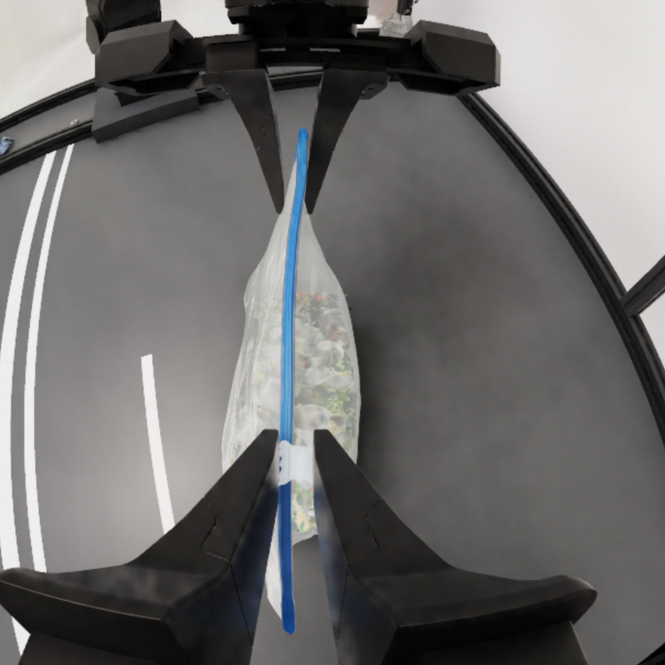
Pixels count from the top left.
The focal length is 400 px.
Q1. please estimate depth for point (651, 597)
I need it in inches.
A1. 8.0 in

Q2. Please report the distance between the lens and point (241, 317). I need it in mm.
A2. 300 mm

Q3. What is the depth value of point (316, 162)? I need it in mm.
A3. 179 mm

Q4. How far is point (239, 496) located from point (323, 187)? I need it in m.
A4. 0.346 m

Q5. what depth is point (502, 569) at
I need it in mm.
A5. 221 mm

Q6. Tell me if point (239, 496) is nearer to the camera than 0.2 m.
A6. Yes

